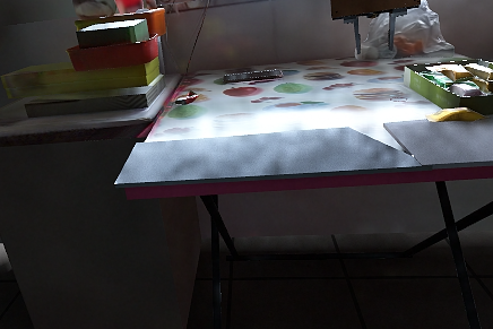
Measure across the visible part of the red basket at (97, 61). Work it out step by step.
Physical size ≈ 22.6 cm
Edges: (70, 61), (158, 47)
Apparent size = √((158 − 70)² + (61 − 47)²) = 89 px
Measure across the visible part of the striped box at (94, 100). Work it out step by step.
Physical size ≈ 36.1 cm
Edges: (27, 113), (162, 89)
Apparent size = √((162 − 27)² + (113 − 89)²) = 137 px
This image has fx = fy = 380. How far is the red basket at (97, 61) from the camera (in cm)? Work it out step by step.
Distance = focal length × physical size ÷ apparent size = 380 × 22.6 ÷ 89 = 96.5 cm
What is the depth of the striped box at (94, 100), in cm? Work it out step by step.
Distance = focal length × physical size ÷ apparent size = 380 × 36.1 ÷ 137 = 100.1 cm
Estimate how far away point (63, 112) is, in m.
0.969
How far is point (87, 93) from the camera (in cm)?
100.7
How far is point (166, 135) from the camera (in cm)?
72.2
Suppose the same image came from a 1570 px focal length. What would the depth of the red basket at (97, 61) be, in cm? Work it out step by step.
Distance = focal length × physical size ÷ apparent size = 1570 × 22.6 ÷ 89 = 398.7 cm
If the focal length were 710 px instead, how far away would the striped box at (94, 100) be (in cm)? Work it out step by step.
Distance = focal length × physical size ÷ apparent size = 710 × 36.1 ÷ 137 = 187.1 cm
